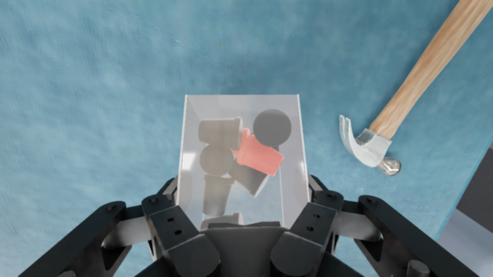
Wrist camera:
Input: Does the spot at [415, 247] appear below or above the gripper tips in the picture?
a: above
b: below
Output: b
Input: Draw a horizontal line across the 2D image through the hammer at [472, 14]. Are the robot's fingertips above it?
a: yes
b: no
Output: b
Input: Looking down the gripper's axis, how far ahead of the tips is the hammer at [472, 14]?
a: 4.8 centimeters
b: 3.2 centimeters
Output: a
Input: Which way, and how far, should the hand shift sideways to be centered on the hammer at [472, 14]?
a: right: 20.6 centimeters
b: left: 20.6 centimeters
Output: a
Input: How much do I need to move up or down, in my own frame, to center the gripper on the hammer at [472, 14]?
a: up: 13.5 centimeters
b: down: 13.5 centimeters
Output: a
